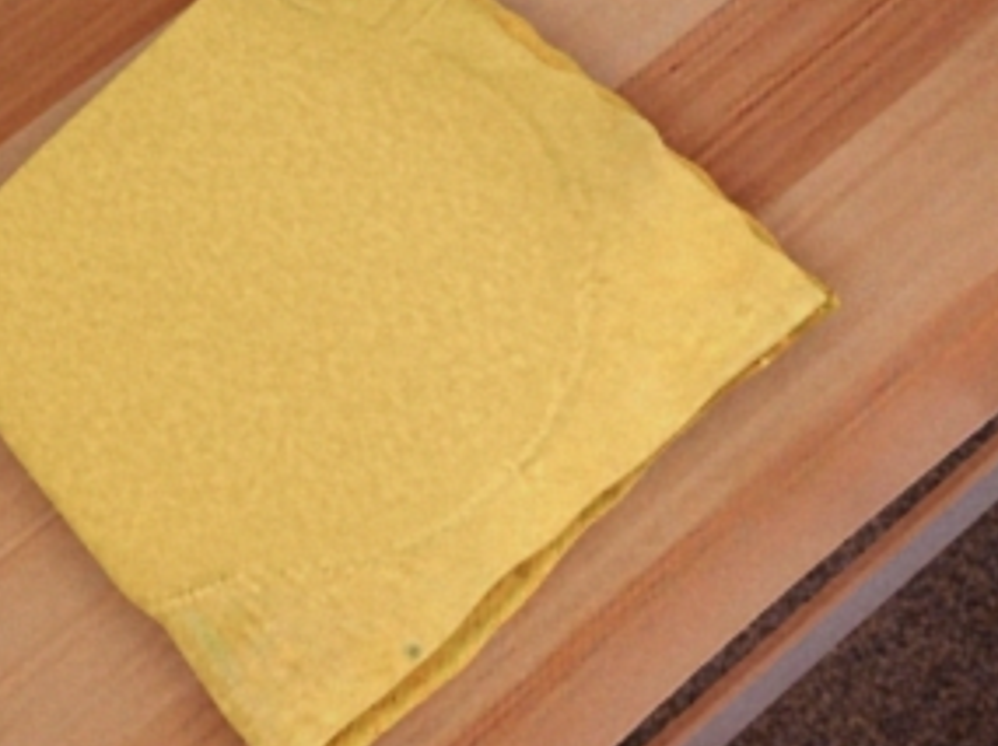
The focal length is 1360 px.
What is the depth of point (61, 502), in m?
0.207
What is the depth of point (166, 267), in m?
0.218
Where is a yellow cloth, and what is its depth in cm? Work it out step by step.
Pixel: (309, 453)
Edges: (94, 559), (591, 81)
Span in pixels = √((591 − 94)² + (559 − 81)²) = 690 px
Actual span ≈ 10.7 cm
Distance from the camera = focal length × actual span / span in pixels = 1360 × 10.7 / 690 = 21.1 cm
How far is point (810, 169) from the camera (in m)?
0.222
